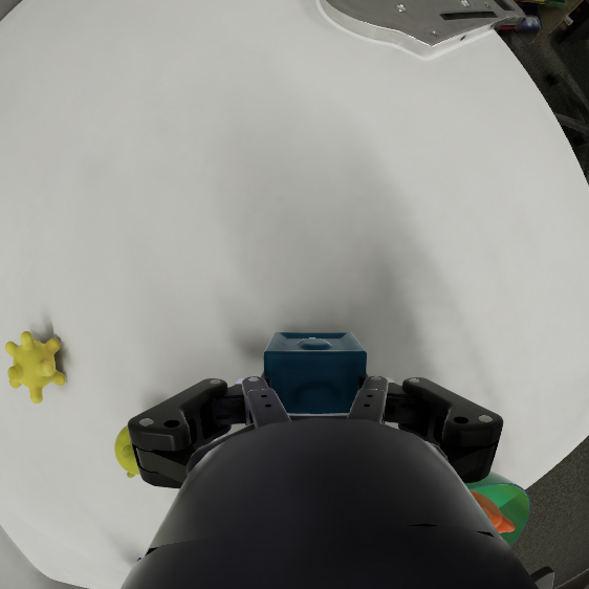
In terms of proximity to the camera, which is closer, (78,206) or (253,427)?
(253,427)

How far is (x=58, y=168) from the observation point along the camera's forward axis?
242 millimetres

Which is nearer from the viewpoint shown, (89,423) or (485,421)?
(485,421)

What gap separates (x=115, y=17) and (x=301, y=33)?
0.890 ft

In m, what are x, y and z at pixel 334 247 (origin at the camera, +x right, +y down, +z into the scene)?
(0.032, -0.037, 0.235)

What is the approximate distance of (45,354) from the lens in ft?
0.74

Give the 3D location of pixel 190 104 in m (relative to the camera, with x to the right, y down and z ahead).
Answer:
(-0.101, -0.177, 0.233)

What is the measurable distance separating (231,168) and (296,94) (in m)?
0.09

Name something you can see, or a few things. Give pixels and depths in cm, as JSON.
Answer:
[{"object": "grey metal plate", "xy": [399, 2], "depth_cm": 19.6}, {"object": "yellow spiky toy", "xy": [38, 358], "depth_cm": 21.5}]

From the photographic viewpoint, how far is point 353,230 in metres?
0.23

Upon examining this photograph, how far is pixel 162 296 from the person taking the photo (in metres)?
0.24

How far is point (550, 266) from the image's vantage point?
0.740 feet

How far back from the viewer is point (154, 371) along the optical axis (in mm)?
248

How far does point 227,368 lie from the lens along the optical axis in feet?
0.80

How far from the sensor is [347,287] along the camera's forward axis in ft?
0.78

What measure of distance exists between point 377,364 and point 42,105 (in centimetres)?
50.1

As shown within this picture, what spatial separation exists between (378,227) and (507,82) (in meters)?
0.25

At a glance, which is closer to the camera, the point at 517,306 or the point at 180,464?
the point at 180,464
